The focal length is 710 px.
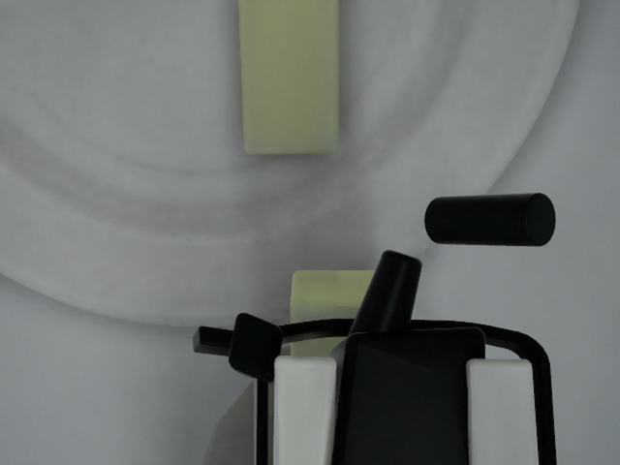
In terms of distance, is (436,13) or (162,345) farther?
(162,345)

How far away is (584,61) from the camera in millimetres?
166

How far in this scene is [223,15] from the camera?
16.1 centimetres

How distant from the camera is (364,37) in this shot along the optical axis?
0.533 feet

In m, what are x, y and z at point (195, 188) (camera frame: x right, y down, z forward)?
(-0.028, -0.011, 0.174)

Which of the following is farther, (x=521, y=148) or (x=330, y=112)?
(x=521, y=148)

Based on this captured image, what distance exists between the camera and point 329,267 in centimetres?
16.7

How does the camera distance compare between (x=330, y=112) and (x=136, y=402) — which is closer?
(x=330, y=112)

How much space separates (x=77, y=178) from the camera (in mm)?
173

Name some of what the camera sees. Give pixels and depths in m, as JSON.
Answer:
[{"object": "pale yellow block", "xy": [297, 106], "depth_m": 0.148}]

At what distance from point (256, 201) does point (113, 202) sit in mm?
35

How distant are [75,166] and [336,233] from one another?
0.216 ft

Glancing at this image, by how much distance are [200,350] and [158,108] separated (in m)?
0.108

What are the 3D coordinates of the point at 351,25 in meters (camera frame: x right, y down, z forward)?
(0.009, -0.047, 0.162)

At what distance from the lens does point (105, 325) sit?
0.606ft

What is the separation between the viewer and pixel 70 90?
6.54 inches

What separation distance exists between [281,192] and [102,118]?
0.046 meters

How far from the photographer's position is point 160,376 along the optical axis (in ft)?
0.620
